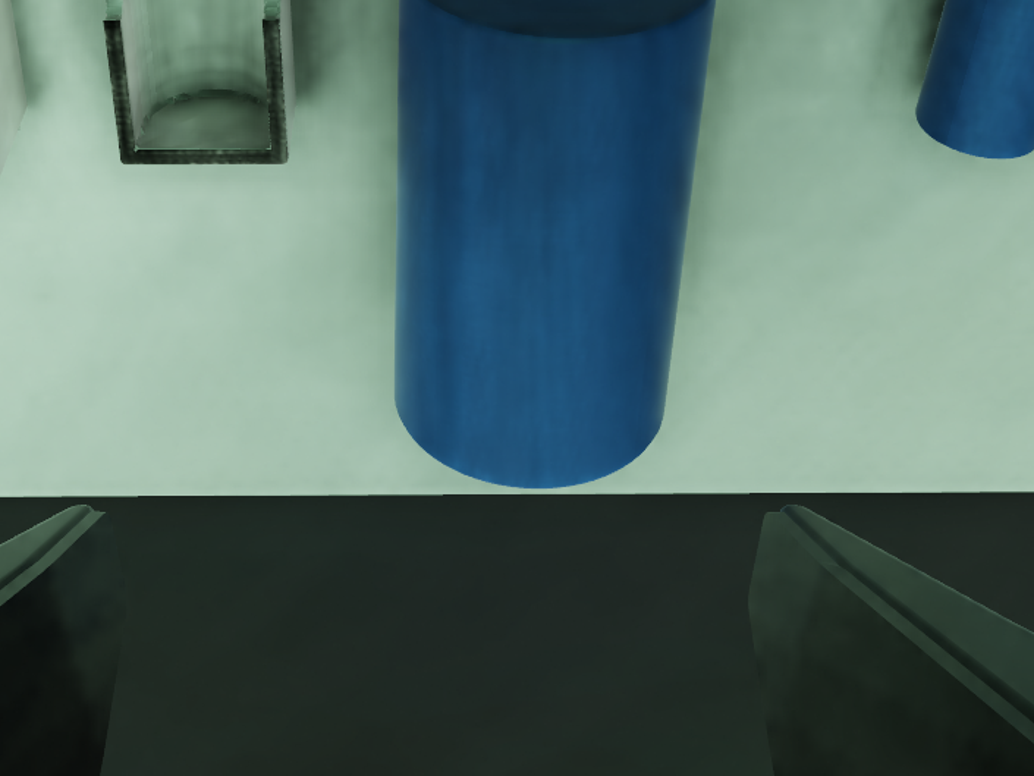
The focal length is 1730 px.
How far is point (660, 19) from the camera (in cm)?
16.6
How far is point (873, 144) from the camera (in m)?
0.208
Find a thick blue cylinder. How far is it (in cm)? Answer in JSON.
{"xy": [506, 159], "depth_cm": 17.1}
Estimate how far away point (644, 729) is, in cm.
27.7
